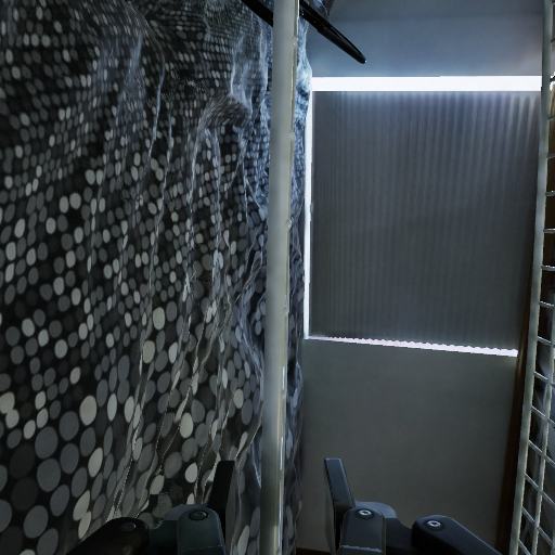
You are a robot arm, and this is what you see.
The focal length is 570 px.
In this image, the depth of the wire shelf located at [279, 323] is roughly 17.5 centimetres.
From the viewpoint of this photo, the spot at pixel [121, 512] is 58.7 centimetres away.
The image puts the black clothes hanger located at [353, 52] at a depth of 53.9 centimetres.
Measured from the camera, the spot at pixel [526, 392] is 43.2 centimetres away.
Checking the spot at pixel [286, 527] against the spot at pixel [49, 292], the farther from the camera turns out to be the spot at pixel [286, 527].
